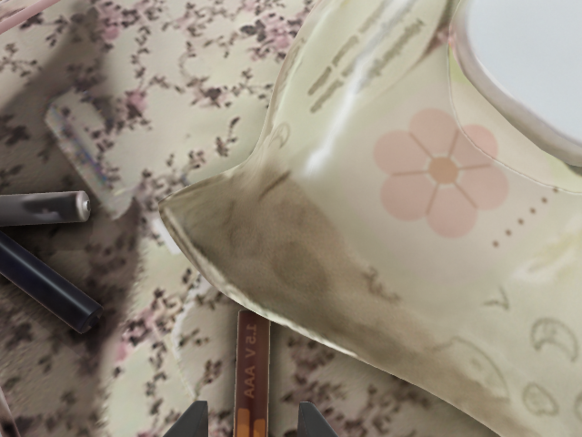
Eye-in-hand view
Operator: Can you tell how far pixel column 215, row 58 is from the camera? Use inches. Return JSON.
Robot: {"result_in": 6.8}
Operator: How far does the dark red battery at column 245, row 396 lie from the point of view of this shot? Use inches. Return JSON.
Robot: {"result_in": 5.3}
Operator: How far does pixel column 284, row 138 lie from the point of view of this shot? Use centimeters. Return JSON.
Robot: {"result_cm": 11.6}
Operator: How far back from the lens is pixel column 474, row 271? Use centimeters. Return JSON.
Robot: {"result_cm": 10.3}
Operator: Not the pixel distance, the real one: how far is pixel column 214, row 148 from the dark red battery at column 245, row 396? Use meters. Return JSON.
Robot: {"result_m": 0.084}
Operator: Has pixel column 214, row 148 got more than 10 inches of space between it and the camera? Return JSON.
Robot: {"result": false}
